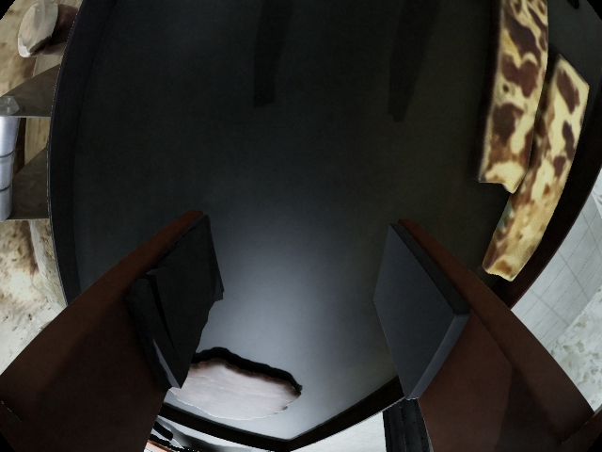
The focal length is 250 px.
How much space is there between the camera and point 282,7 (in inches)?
2.89

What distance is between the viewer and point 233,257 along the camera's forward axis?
0.125 m

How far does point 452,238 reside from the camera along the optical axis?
4.52 inches

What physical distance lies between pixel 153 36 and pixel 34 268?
50.2 centimetres

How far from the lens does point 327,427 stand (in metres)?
0.215

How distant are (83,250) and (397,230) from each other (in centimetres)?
19.5

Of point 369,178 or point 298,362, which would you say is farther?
point 298,362

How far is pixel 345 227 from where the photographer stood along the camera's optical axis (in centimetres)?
11.5

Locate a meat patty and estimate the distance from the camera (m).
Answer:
[235,387], 0.171 m

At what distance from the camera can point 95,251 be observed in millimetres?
131

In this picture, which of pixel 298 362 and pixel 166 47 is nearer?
pixel 166 47

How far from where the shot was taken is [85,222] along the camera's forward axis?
0.121 meters

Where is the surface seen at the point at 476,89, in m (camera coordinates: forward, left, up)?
(0.082, -0.079, 0.061)

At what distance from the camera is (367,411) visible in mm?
180

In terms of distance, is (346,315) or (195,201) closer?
(195,201)

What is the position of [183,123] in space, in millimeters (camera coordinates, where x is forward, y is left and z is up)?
(96, 52, 45)

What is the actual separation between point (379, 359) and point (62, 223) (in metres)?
0.239

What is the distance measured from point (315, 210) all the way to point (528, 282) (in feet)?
0.449

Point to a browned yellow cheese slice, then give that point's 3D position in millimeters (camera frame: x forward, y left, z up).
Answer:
(515,86), at (71, -97, 63)
